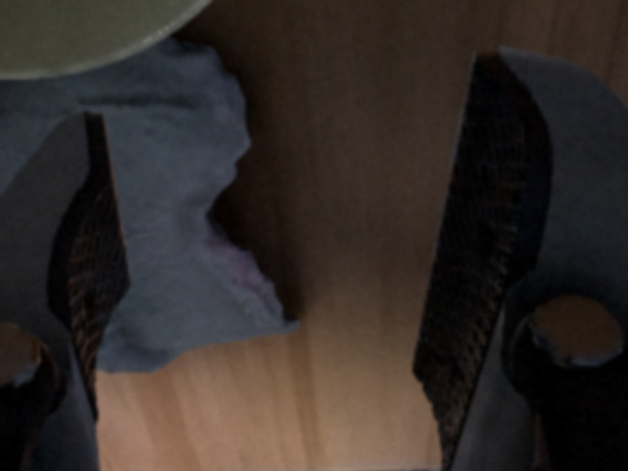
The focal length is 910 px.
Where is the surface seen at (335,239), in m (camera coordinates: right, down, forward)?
(0.007, 0.002, 0.314)

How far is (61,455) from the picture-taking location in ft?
0.295

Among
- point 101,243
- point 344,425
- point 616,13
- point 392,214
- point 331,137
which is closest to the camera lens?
point 101,243

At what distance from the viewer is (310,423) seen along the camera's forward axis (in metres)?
0.401

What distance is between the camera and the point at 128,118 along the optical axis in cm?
24.6

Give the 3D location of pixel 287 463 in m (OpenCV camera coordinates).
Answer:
(-0.013, 0.108, 0.426)

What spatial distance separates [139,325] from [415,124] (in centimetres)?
11.4

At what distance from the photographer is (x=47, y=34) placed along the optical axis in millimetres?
185

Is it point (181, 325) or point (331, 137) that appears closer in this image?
point (331, 137)

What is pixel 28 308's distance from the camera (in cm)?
9.6

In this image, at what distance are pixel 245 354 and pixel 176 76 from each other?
0.145 m

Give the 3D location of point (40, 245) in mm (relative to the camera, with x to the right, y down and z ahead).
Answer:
(-31, 1, 102)

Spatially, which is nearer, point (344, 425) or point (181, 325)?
point (181, 325)

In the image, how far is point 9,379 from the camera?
8.0 centimetres

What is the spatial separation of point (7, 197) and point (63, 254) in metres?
0.012

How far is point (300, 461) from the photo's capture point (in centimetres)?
42.5

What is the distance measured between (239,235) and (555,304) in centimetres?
23.5

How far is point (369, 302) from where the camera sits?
34.0 cm

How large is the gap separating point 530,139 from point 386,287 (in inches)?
9.72

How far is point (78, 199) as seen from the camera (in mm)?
107

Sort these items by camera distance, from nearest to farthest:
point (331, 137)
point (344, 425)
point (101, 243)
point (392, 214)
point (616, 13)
point (101, 243) < point (616, 13) < point (331, 137) < point (392, 214) < point (344, 425)

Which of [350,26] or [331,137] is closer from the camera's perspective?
[350,26]

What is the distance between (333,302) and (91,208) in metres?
0.237
